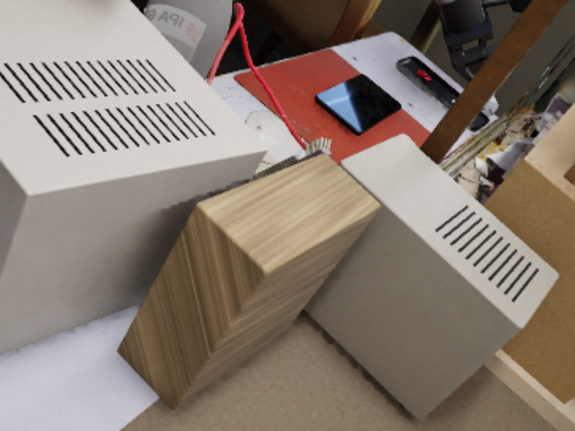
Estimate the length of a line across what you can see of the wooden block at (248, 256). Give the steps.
Physical size ≈ 20.9 cm
Edges: (149, 386), (327, 154)
Size in the image = √((327 - 149)² + (386 - 154)²) = 292 px
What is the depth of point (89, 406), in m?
0.464
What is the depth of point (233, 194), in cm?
43.5
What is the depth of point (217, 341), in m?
0.444
